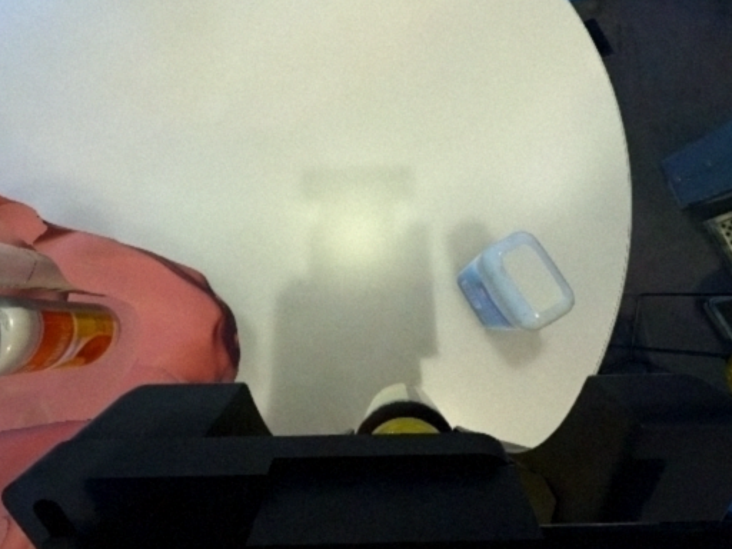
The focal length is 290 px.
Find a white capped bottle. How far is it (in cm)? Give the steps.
Position in the image: (59, 343)
Opposite edges: (28, 297), (38, 371)
Apparent span = √((38 − 28)² + (371 − 297)²) = 75 px
True span ≈ 5.4 cm
Distance = focal length × true span ÷ apparent span = 290 × 5.4 ÷ 75 = 20.9 cm
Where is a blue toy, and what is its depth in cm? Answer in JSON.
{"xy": [718, 169], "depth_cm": 120.1}
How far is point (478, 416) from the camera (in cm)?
25.3
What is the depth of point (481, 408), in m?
0.25
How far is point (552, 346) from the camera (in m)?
0.26
